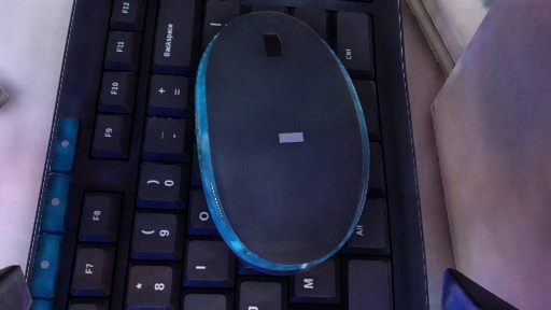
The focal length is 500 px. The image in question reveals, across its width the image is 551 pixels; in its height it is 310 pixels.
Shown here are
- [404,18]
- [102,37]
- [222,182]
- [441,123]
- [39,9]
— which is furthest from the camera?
[404,18]

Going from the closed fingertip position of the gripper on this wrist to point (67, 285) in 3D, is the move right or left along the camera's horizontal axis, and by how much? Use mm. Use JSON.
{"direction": "left", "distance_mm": 66}

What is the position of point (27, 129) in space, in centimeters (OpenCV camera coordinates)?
(-11.0, -1.1, 22.5)

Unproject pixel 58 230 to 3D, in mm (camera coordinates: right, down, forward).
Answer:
(-79, 28, 185)

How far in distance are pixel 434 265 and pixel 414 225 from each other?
7.0 cm

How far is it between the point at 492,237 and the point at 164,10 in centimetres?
17.0

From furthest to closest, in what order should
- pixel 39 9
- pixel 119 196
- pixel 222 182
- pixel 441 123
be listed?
pixel 441 123
pixel 39 9
pixel 119 196
pixel 222 182

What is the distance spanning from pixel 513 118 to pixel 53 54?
20.3 cm

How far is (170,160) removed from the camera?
200mm

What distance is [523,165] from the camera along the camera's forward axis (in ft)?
0.604

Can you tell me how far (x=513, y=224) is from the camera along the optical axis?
193 mm

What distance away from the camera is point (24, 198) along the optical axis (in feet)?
0.701

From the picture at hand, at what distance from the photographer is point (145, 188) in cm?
19.1

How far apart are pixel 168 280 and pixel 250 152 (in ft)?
0.195

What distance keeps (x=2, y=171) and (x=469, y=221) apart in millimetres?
211

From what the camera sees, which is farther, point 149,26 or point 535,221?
point 149,26

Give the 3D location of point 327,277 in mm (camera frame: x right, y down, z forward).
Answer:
(19, 45, 187)

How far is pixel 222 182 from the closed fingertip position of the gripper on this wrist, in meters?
0.058

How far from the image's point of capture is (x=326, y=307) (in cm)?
18.6

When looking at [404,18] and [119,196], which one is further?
[404,18]

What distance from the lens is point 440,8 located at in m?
0.281

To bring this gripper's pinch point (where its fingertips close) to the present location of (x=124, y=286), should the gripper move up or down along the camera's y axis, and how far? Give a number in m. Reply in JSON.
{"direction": "down", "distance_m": 0.019}

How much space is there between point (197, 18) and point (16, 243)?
12.1 centimetres

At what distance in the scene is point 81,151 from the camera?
19.7cm

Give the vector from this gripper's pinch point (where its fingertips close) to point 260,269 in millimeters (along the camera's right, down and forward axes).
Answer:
(3, 12, 72)

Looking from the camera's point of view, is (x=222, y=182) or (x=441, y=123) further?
(x=441, y=123)

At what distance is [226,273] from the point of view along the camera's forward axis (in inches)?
7.24
